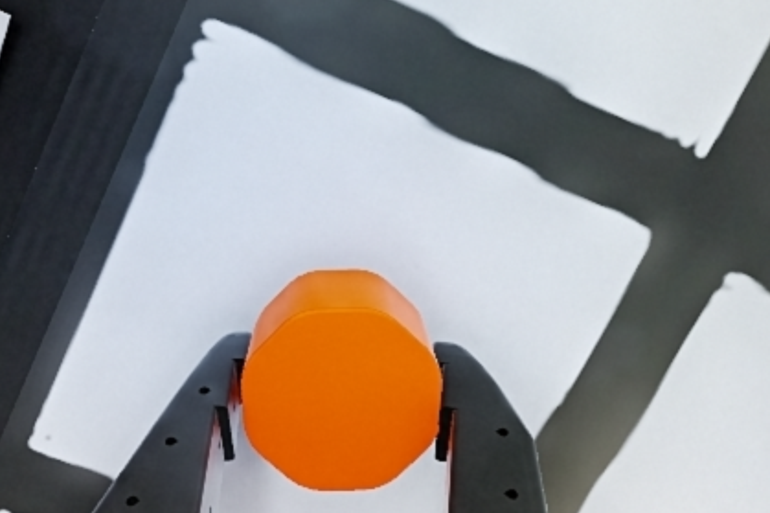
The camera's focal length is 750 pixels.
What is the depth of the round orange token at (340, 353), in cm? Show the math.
Real size ≈ 3.5 cm
Endpoints: (340, 268), (340, 490)
Size in the image = 490 − 268 = 222 px
Distance from the camera = focal length × real size ÷ size in the image = 750 × 3.5 ÷ 222 = 11.8 cm
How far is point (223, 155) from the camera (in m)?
0.126
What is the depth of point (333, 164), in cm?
12.6
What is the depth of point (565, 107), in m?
0.124
